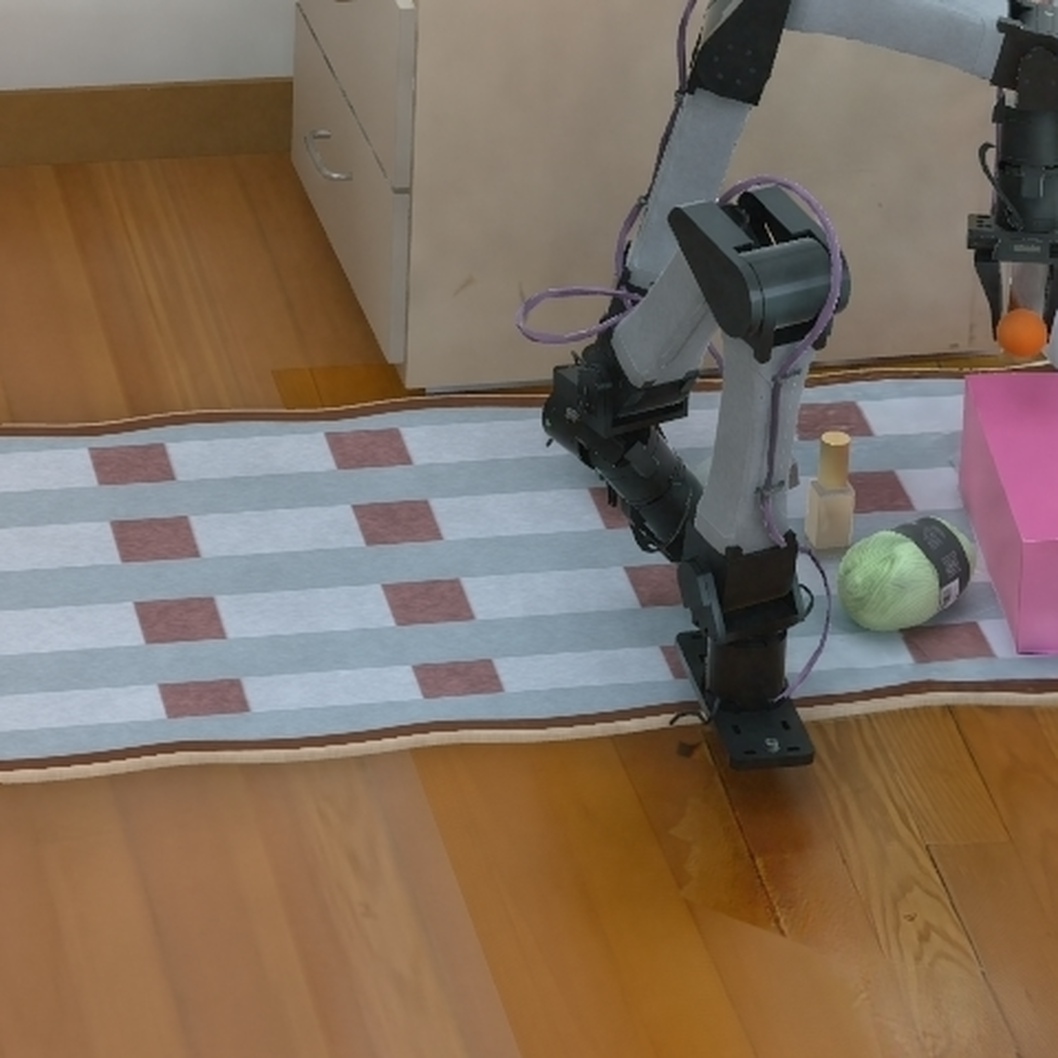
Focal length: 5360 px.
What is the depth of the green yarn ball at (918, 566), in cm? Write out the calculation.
Actual span ≈ 12.2 cm
Edges: (842, 605), (969, 542)
Apparent span = √((969 - 842)² + (605 - 542)²) = 142 px
Depth = focal length × actual span / apparent span = 5360 × 12.2 / 142 = 460.5 cm
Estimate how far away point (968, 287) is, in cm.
485.7
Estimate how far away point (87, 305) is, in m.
4.891
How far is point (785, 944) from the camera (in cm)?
402.9
